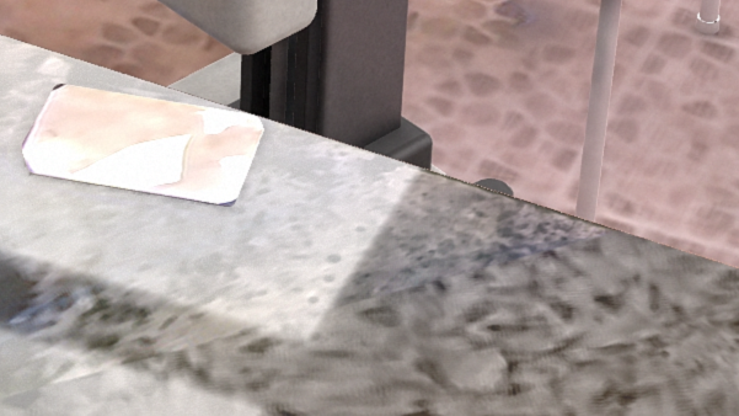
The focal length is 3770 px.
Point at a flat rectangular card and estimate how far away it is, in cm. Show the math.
Location: (150, 133)
Opposite edges: (32, 126), (250, 162)
Span in pixels = √((250 − 32)² + (162 − 126)²) = 221 px
True span ≈ 15.2 cm
Distance = focal length × true span / span in pixels = 3770 × 15.2 / 221 = 259.3 cm
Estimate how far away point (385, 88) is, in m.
3.303
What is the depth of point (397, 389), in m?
2.354
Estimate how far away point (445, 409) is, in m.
2.340
